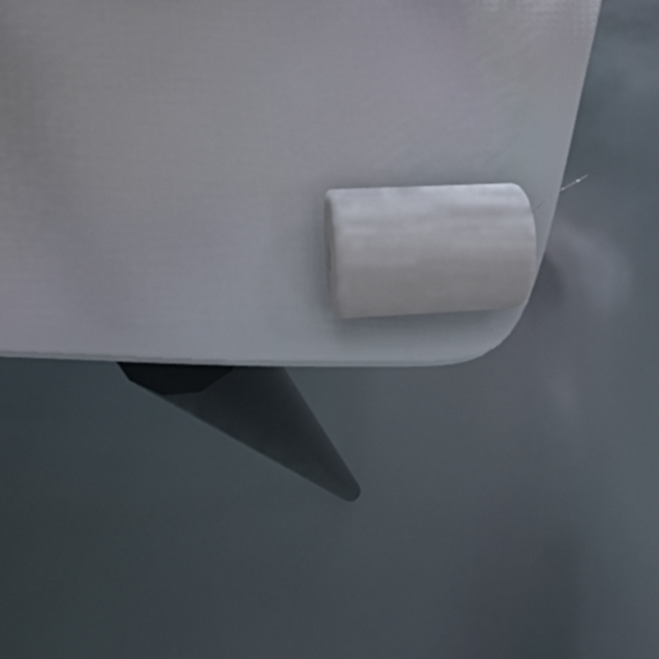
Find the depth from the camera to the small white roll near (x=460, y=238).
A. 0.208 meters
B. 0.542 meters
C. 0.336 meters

A. 0.208 meters

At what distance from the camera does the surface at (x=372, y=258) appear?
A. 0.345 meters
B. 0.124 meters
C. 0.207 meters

C. 0.207 meters

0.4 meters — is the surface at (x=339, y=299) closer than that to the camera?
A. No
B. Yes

B. Yes

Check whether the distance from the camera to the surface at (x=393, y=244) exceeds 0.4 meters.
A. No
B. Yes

A. No

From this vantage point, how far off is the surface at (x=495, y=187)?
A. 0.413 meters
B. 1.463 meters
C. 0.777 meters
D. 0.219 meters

D. 0.219 meters

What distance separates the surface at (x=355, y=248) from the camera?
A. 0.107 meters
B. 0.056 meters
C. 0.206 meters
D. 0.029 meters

C. 0.206 meters

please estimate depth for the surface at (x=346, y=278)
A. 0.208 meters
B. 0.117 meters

A. 0.208 meters

